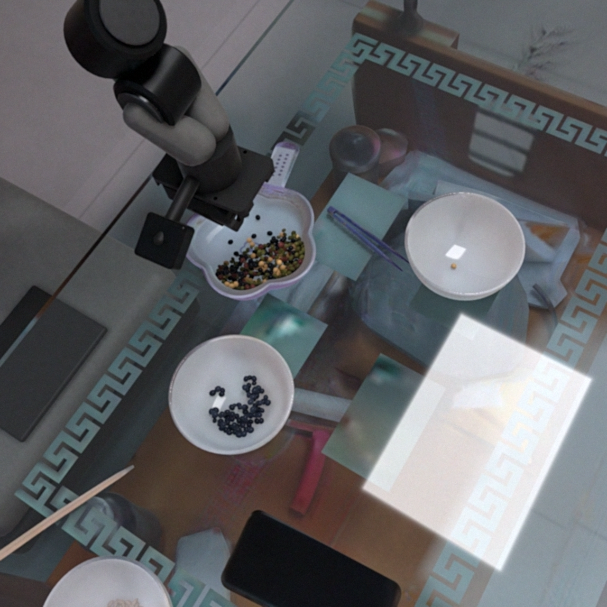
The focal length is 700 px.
<question>Before the grasp: does the white bowl at (x=482, y=259) fit within a 200 mm grip aperture?</question>
<answer>Yes.</answer>
